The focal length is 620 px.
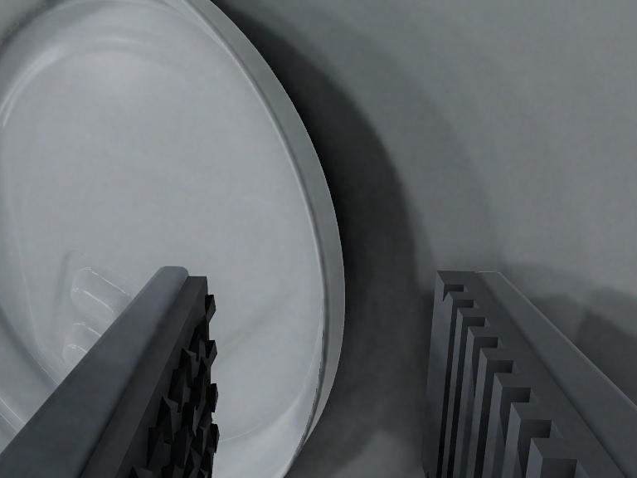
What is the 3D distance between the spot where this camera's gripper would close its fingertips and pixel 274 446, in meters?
0.026

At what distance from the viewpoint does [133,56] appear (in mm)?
95

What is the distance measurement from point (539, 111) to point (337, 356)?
38mm

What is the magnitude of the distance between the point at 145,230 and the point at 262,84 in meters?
0.043

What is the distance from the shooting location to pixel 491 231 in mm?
81

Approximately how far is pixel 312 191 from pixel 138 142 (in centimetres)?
4.1

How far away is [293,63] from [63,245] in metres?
0.056

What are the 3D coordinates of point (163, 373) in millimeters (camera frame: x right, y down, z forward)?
(-12, 10, 47)

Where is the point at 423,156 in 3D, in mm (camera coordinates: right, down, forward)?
(14, -11, 82)

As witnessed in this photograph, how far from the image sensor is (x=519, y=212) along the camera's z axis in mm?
79

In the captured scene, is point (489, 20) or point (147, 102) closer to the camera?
point (489, 20)

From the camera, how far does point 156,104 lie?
0.313ft

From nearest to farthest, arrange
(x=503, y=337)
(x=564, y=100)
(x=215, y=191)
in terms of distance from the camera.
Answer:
(x=503, y=337)
(x=564, y=100)
(x=215, y=191)

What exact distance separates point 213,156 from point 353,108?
0.023 metres

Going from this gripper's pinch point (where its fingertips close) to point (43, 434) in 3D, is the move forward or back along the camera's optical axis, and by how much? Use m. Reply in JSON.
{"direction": "back", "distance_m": 0.034}

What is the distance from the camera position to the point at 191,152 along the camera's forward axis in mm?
95

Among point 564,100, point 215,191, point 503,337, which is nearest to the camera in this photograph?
point 503,337

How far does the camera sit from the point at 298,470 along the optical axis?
105 mm

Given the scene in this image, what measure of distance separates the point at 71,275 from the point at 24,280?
14 millimetres

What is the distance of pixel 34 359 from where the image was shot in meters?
0.125

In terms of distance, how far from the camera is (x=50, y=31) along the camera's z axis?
0.331 feet

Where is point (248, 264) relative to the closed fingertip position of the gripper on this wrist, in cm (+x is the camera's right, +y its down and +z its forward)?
(-1.2, -1.1, 2.5)

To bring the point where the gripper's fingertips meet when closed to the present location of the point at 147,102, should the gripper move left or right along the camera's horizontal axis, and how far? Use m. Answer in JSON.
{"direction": "left", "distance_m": 0.028}

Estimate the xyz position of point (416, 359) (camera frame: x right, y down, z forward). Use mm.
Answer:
(14, 17, 90)

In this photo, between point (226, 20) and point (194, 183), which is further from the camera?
point (194, 183)

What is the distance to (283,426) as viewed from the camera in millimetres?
90

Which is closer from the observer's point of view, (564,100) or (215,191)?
(564,100)
